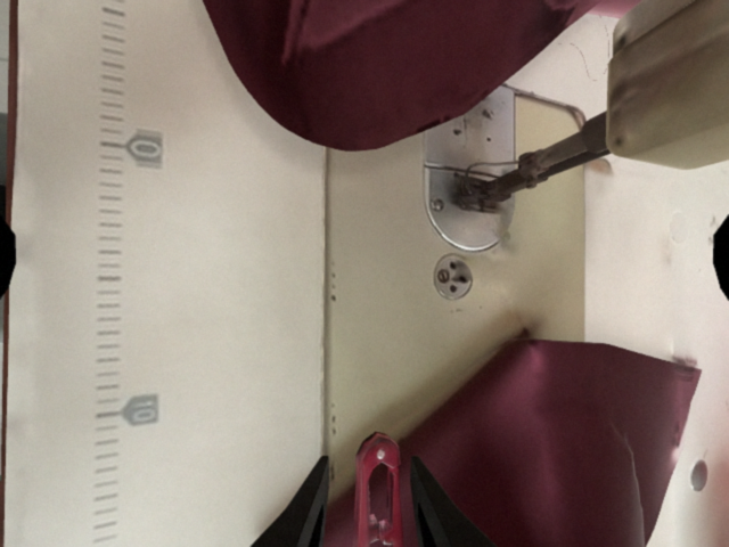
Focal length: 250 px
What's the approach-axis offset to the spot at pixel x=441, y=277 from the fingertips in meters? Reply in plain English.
Something like 0.039 m.
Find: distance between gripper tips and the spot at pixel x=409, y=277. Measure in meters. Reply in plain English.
The spot at pixel x=409, y=277 is 0.087 m away.
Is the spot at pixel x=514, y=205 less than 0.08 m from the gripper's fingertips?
Nope
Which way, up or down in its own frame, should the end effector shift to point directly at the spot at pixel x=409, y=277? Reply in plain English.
To aim directly at the spot at pixel x=409, y=277, the end effector must shift, in its own frame, up.
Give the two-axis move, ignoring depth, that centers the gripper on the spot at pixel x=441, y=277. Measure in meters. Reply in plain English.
Approximately 0.039 m to the right and 0.077 m up.
